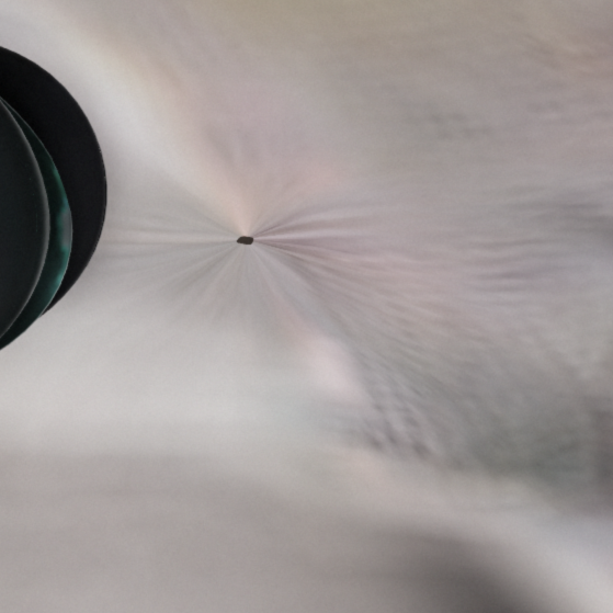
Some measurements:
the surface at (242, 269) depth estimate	33.3 cm.
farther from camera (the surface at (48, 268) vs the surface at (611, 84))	The surface at (611, 84).
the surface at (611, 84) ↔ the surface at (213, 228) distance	15.5 cm.
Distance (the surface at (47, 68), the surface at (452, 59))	14.5 cm.
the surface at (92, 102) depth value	29.9 cm.
